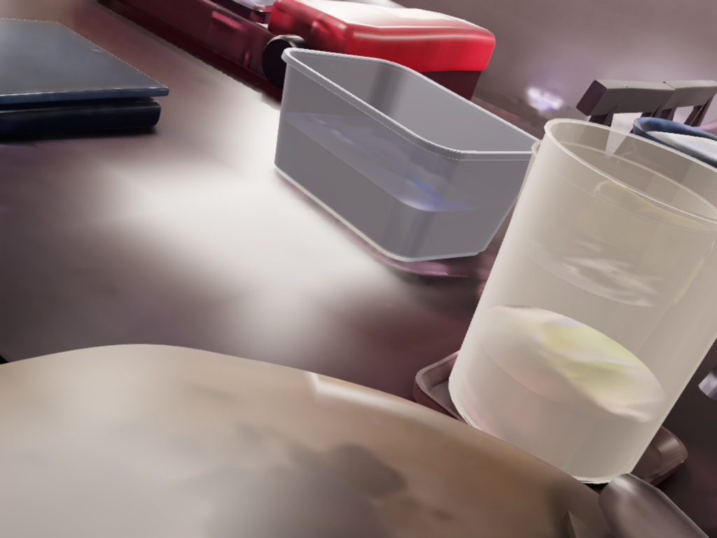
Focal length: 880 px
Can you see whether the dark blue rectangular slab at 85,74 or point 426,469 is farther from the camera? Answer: The dark blue rectangular slab at 85,74 is further away.
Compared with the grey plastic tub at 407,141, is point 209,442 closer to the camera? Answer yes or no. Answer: yes
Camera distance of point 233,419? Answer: About 26.4 centimeters.
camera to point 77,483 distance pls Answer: Roughly 22.1 centimeters from the viewpoint.
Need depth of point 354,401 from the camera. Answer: It's roughly 29.3 centimeters from the lens.
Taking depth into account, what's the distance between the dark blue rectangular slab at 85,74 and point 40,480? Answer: It comes to 36.0 centimeters.
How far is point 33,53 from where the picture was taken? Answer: Approximately 53.3 centimeters.
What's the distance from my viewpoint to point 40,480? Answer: The depth is 21.8 centimeters.
